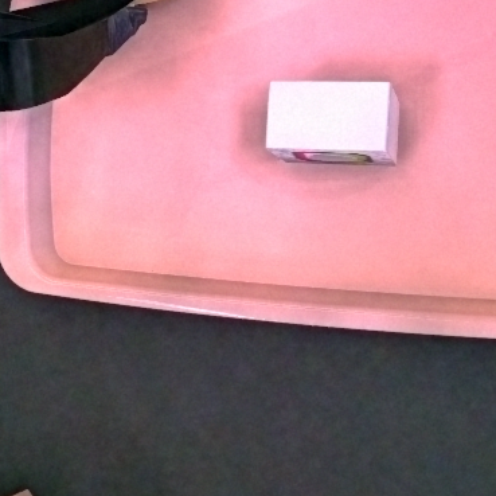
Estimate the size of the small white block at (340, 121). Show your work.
Actual size ≈ 4.3 cm
Edge pixels: (267, 119), (398, 124)
Size in pixels = √((398 - 267)² + (124 - 119)²) = 131 px
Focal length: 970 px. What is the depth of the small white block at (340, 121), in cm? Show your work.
Depth = focal length × actual size / size in pixels = 970 × 4.3 / 131 = 31.8 cm
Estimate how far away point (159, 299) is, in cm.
33.6
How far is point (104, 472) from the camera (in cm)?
35.0
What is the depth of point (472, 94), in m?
0.318
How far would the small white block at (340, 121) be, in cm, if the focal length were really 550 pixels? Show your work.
Depth = focal length × actual size / size in pixels = 550 × 4.3 / 131 = 18.1 cm
